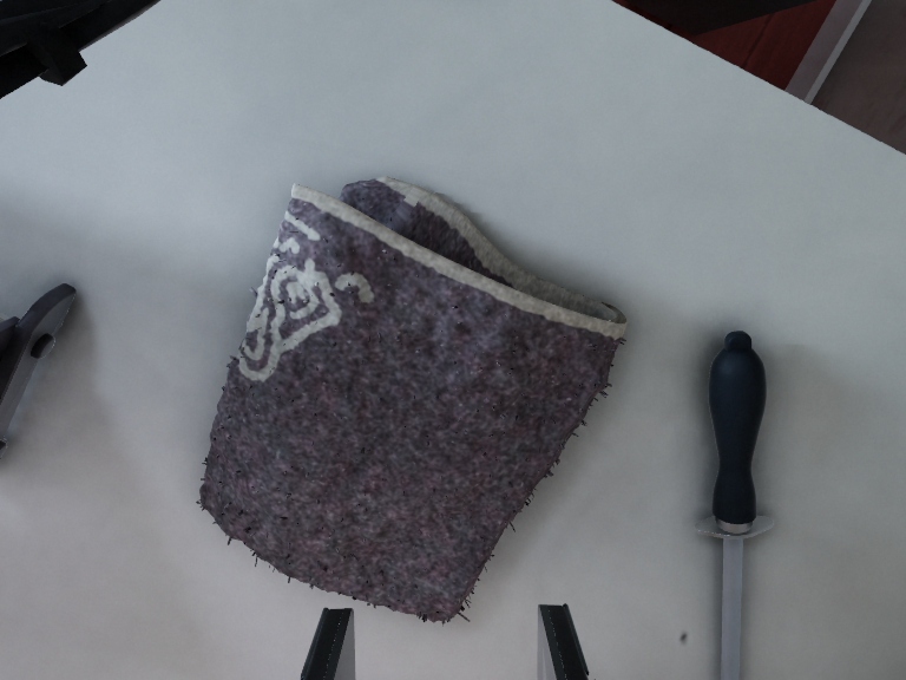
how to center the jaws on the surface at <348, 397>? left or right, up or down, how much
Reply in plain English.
Lining the jaws up with the surface at <348, 397> requires a translation of 1.7 inches to the left and 1.1 inches up.
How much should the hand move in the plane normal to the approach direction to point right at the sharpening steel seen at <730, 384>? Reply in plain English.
The end effector points straight at the sharpening steel seen at <730, 384> after shifting 5.1 inches to the right and 1.2 inches up.
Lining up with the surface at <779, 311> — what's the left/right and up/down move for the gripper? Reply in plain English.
The alignment correction needed for the surface at <779, 311> in the gripper's own frame is 6.2 inches to the right and 2.5 inches up.
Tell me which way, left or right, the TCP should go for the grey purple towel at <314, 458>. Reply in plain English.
The lateral correction needed for the grey purple towel is to the left.
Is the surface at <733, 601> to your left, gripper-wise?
No.
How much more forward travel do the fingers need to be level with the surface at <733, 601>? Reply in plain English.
The remaining forward travel before the fingers are even with the surface at <733, 601> is 7.7 inches.
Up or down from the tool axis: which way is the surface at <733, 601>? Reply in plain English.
For pointing at the surface at <733, 601>, the required vertical shift in the gripper's frame is down.
